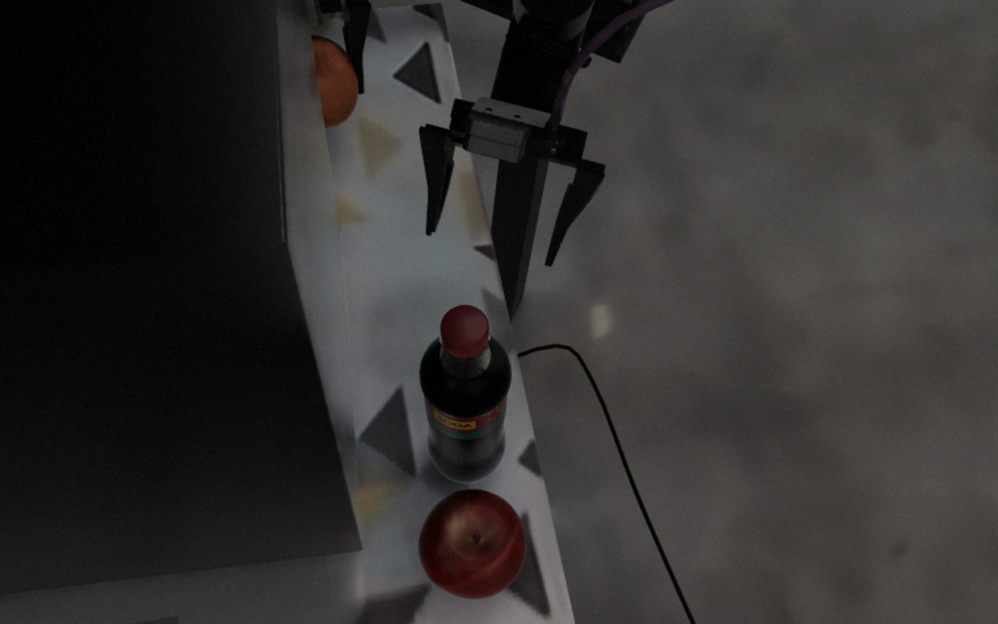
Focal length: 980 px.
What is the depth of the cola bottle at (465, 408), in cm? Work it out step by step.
Actual size ≈ 5.8 cm
Opposite edges: (425, 410), (505, 407)
Apparent size = √((505 - 425)² + (410 - 407)²) = 80 px
Depth = focal length × actual size / apparent size = 980 × 5.8 / 80 = 71.0 cm
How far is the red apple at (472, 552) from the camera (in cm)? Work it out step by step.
Actual size ≈ 8.2 cm
Opposite edges: (472, 489), (472, 599)
Apparent size = 599 - 489 = 110 px
Depth = focal length × actual size / apparent size = 980 × 8.2 / 110 = 73.1 cm
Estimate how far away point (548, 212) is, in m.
1.865
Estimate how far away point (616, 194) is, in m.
1.894
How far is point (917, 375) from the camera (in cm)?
176.2
